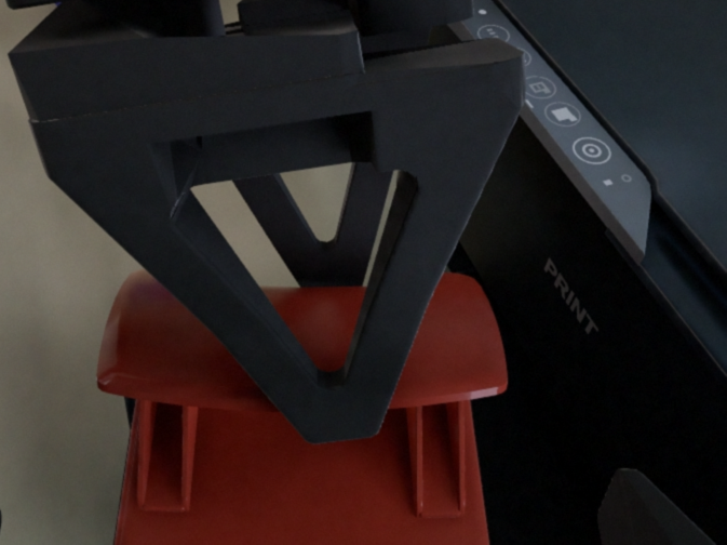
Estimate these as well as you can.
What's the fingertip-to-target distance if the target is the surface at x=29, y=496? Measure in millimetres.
284 mm
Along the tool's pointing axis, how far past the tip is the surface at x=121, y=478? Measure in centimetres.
14.4 cm
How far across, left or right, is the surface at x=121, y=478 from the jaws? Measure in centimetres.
Left: 9.4 cm
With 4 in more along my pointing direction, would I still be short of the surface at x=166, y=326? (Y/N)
N
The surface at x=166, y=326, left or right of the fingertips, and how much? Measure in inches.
Left: 1.2 in
